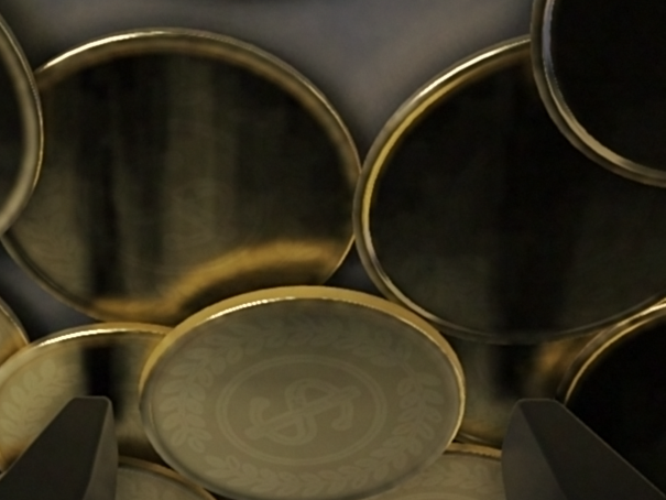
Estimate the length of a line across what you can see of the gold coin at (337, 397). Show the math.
Physical size: about 3.3 cm
Edges: (137, 397), (465, 397)
Apparent size = 465 - 137 = 328 px
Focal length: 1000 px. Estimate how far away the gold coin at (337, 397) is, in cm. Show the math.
Distance = focal length * physical size / apparent size = 1000 * 3.3 / 328 = 10.1 cm
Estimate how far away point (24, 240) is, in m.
0.09
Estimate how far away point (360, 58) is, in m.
0.08
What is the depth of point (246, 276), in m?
0.10
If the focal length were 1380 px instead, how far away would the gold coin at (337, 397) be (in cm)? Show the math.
Distance = focal length * physical size / apparent size = 1380 * 3.3 / 328 = 13.9 cm
